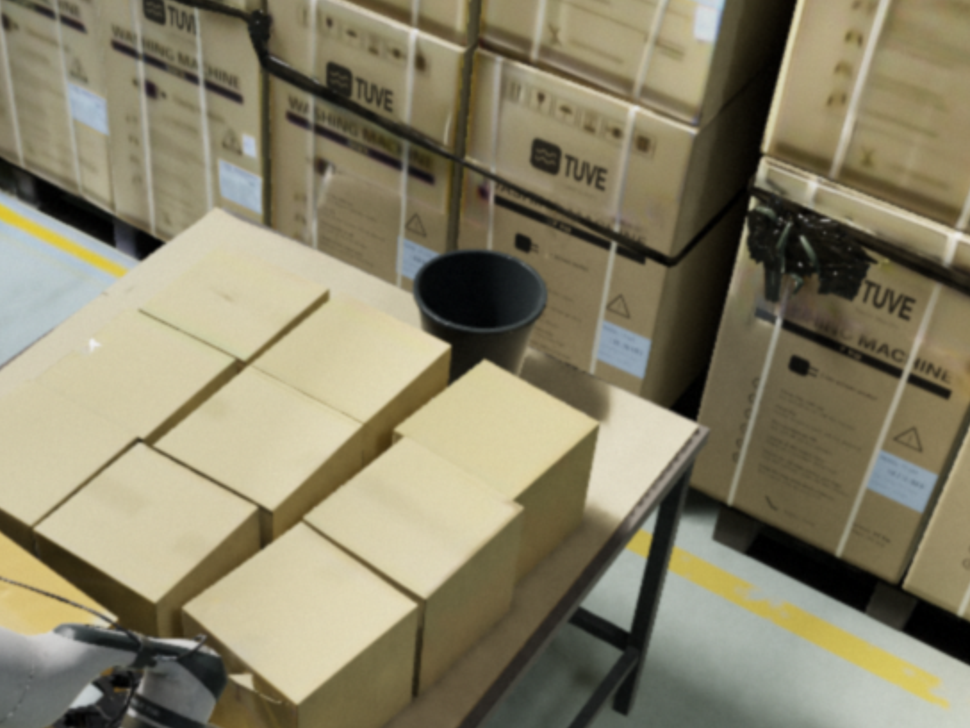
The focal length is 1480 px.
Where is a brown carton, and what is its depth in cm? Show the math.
Position in the image: (428, 541)
Edge pixels: (364, 469), (490, 628)
Size in the image = √((490 − 364)² + (628 − 469)²) = 203 px
Real size ≈ 35.4 cm
Depth = focal length × real size / size in the image = 1480 × 35.4 / 203 = 258.1 cm
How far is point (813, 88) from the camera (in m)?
3.021
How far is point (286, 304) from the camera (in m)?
2.787
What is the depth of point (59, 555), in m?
2.356
